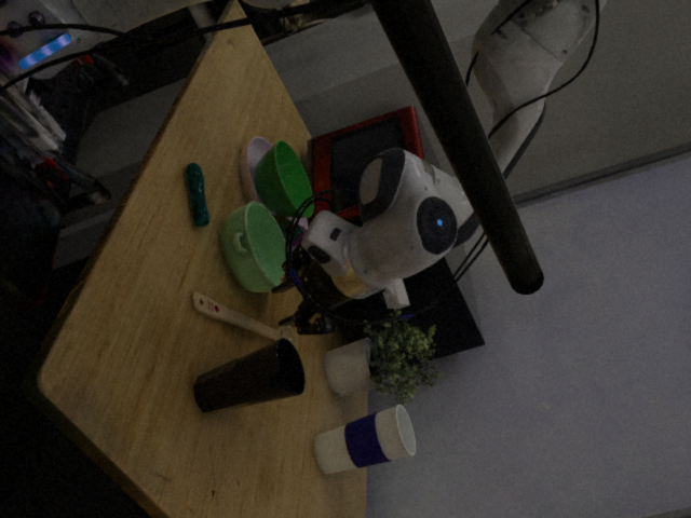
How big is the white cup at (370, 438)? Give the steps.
Actual size ≈ 17.6 cm
Endpoints: (314, 452), (413, 428)
Size in pixels = sqrt((413 - 314)^2 + (452 - 428)^2) = 102 px
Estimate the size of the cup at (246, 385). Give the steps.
Actual size ≈ 14.3 cm
Endpoints: (198, 407), (301, 361)
Size in pixels = sqrt((301 - 198)^2 + (407 - 361)^2) = 113 px
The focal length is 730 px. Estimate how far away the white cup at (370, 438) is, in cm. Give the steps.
Depth = focal length * actual size / size in pixels = 730 * 17.6 / 102 = 126.0 cm
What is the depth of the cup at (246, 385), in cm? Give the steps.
Depth = focal length * actual size / size in pixels = 730 * 14.3 / 113 = 92.4 cm
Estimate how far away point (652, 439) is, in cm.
137.2
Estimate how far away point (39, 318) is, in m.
1.92
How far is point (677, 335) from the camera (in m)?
1.54
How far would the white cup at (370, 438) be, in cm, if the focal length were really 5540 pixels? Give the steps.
Depth = focal length * actual size / size in pixels = 5540 * 17.6 / 102 = 955.9 cm
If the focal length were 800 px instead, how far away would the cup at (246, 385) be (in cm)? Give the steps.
Depth = focal length * actual size / size in pixels = 800 * 14.3 / 113 = 101.2 cm
